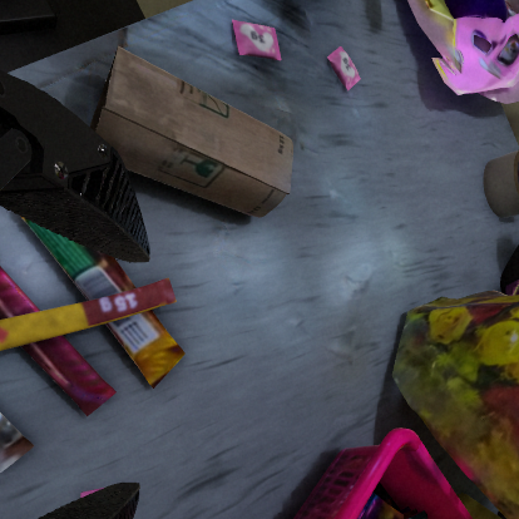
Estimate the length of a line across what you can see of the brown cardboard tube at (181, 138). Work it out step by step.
Physical size ≈ 15.4 cm
Edges: (100, 95), (286, 194)
Size in the image = √((286 - 100)² + (194 - 95)²) = 211 px
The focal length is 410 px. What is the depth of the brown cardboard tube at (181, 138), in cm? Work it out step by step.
Distance from the camera = focal length · physical size / size in the image = 410 · 15.4 / 211 = 29.9 cm
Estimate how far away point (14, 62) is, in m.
0.648
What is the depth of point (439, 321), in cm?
43.4
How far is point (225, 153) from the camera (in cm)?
29.6
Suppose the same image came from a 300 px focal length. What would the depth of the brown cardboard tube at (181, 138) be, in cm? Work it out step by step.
Distance from the camera = focal length · physical size / size in the image = 300 · 15.4 / 211 = 21.9 cm
